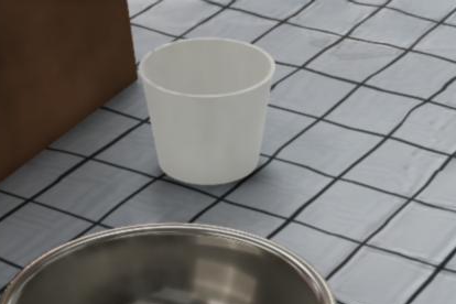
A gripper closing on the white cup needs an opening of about 2 in.
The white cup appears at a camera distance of 31 in.
